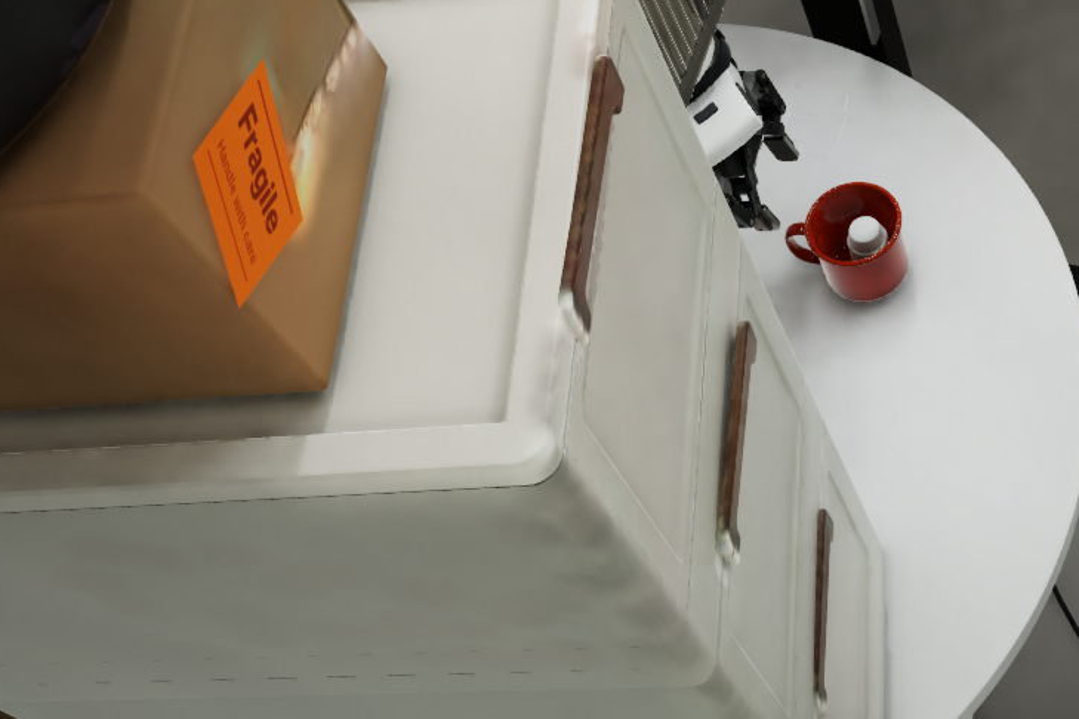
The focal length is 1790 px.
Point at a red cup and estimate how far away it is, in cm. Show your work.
Pixel: (829, 240)
Endpoints: (817, 199), (901, 283)
Size in pixels = sqrt((901 - 817)^2 + (283 - 199)^2) = 119 px
Actual size: about 11.3 cm
Distance from the camera = focal length * actual size / size in pixels = 1790 * 11.3 / 119 = 170.0 cm
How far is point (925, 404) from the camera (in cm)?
161.9
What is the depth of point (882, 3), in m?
1.984
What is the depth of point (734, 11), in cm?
289.4
